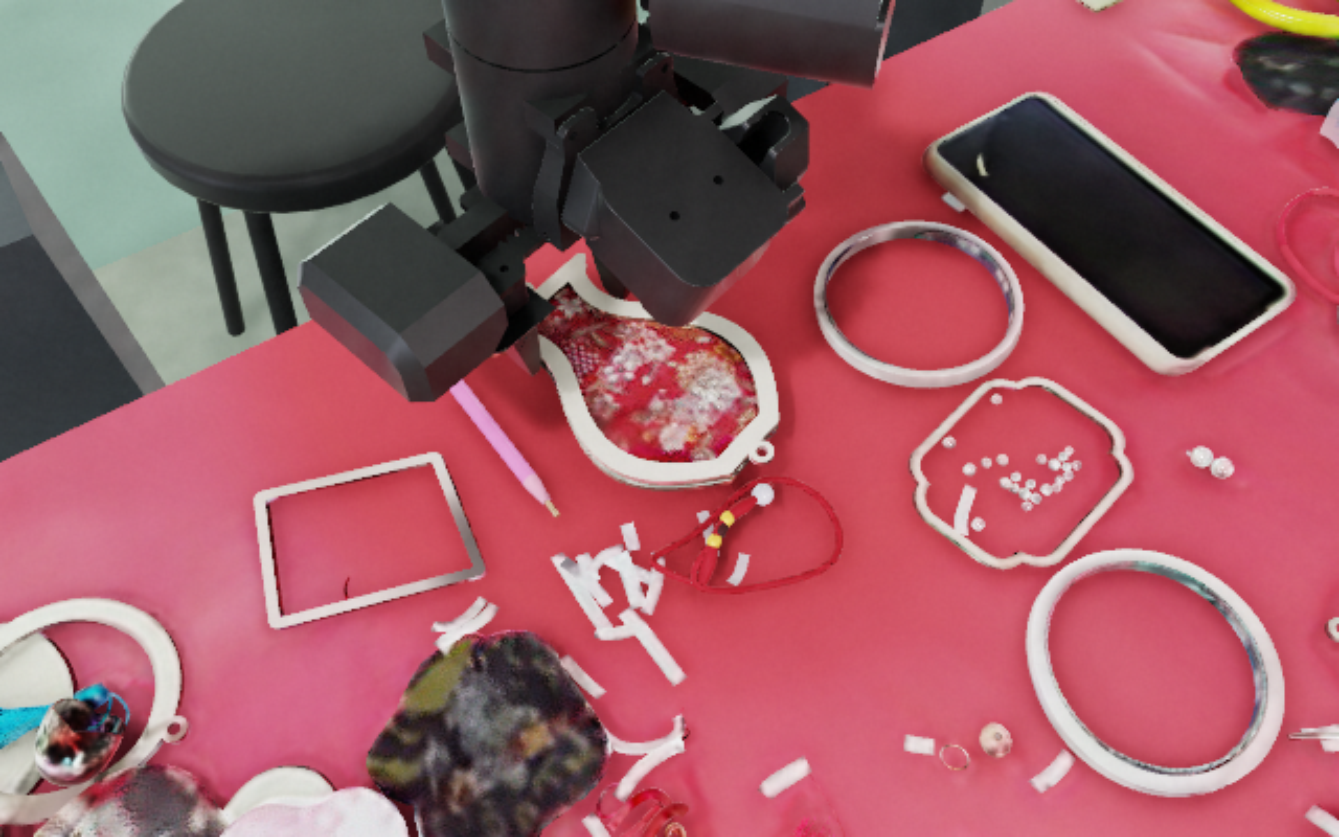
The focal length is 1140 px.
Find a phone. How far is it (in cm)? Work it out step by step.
Pixel: (1045, 174)
Endpoints: (965, 125), (1239, 338)
Apparent size = sqrt((1239 - 965)^2 + (338 - 125)^2) = 347 px
Actual size: about 16.0 cm
Depth = focal length * actual size / apparent size = 1140 * 16.0 / 347 = 52.6 cm
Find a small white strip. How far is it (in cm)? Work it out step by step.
Pixel: (647, 639)
Endpoints: (624, 611), (681, 681)
Apparent size = sqrt((681 - 624)^2 + (681 - 611)^2) = 90 px
Actual size: about 3.4 cm
Depth = focal length * actual size / apparent size = 1140 * 3.4 / 90 = 43.1 cm
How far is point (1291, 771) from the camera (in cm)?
39.3
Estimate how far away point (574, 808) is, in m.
0.386
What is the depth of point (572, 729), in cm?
39.7
